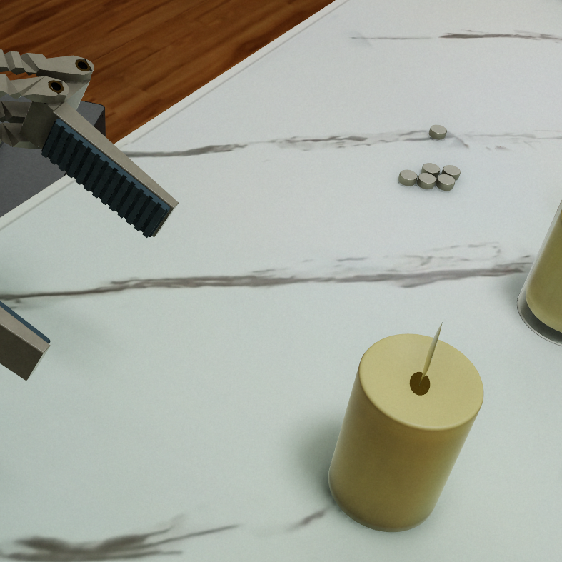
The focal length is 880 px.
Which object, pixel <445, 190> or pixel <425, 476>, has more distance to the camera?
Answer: pixel <445, 190>
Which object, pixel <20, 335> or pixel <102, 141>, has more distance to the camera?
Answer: pixel <102, 141>
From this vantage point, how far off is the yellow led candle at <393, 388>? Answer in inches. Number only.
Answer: 13
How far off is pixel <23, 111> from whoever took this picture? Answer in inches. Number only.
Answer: 14
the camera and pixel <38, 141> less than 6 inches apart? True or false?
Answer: False.
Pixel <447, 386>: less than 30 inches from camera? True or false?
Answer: True.
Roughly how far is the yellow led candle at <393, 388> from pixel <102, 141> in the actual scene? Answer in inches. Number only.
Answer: 6
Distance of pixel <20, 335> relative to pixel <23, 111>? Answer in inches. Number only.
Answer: 5
